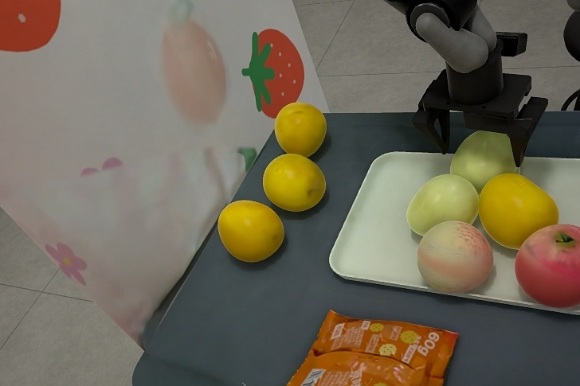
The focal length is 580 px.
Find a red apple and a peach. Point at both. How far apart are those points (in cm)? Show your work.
Red apple: at (556, 274), depth: about 54.9 cm
Peach: at (458, 259), depth: about 59.7 cm
Gap in the image plane: about 8.1 cm
Depth gap = 59.7 - 54.9 = 4.8 cm
Total distance = sqrt(gap in the image plane^2 + depth gap^2) = sqrt(8.1^2 + 4.8^2) = 9.4 cm
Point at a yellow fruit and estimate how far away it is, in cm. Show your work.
Pixel: (260, 240)
Opposite edges: (218, 231), (284, 231)
Size in pixels = 284 - 218 = 66 px
True size: about 8.5 cm
Distance from the camera = focal length * true size / size in pixels = 580 * 8.5 / 66 = 74.7 cm
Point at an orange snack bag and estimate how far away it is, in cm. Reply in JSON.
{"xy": [358, 384], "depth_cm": 56.8}
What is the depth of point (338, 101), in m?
2.233
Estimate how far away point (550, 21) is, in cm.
216.3
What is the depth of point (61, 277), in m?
2.034
